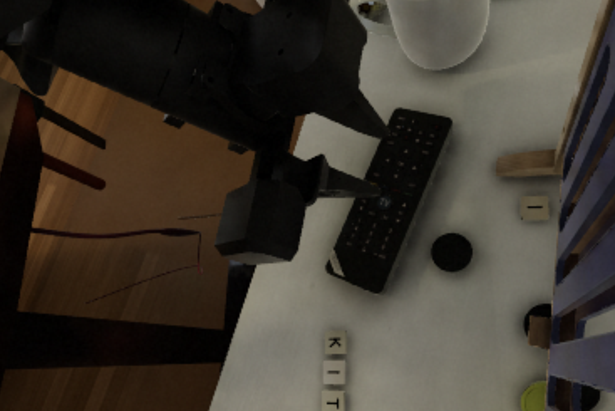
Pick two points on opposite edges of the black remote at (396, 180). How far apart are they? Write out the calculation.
Real size ≈ 16.2 cm
Endpoints: (352, 285), (425, 112)
Size in the image = √((425 - 352)² + (285 - 112)²) = 188 px
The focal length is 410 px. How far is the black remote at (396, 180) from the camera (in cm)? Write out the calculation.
Depth = focal length · real size / size in the image = 410 · 16.2 / 188 = 35.3 cm
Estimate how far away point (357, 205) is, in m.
0.35
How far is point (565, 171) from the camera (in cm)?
26.8
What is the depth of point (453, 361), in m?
0.32
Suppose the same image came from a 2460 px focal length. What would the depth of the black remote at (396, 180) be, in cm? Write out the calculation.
Depth = focal length · real size / size in the image = 2460 · 16.2 / 188 = 212.0 cm
